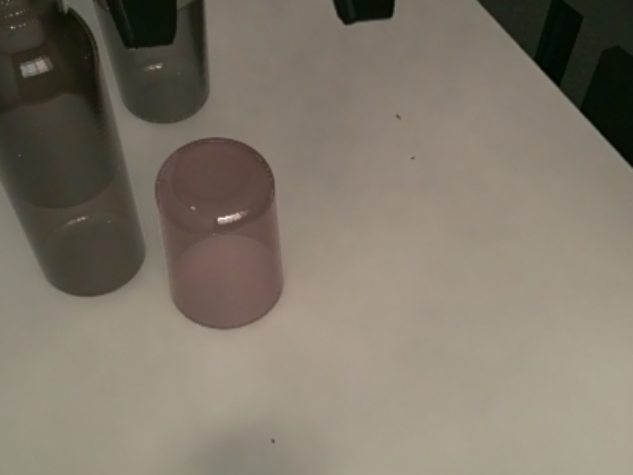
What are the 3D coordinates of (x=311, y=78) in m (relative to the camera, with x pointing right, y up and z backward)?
(-0.003, 0.116, -0.635)

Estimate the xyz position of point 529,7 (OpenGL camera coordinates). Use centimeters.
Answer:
(45.1, 48.7, -182.4)

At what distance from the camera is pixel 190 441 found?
0.474 m

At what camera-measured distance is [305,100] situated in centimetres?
62.2

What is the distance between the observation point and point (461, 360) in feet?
1.654

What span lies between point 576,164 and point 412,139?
0.115 meters

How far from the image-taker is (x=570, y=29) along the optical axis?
3.325 ft

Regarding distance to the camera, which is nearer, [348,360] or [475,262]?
[348,360]

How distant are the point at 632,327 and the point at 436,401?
134mm

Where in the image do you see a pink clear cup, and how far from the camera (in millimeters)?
(204,256), 455 millimeters

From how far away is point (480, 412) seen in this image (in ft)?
1.592

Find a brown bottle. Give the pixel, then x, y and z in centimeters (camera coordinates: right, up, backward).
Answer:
(62, 155), at (-12.0, 3.9, -41.7)

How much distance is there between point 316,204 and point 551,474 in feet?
0.734

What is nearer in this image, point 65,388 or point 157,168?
point 65,388

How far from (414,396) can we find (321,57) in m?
0.279

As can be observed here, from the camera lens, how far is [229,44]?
653 mm

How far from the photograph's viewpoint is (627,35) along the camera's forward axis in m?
0.069

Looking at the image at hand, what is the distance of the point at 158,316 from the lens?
0.518 metres

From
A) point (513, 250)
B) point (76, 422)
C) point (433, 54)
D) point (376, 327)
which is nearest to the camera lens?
point (76, 422)
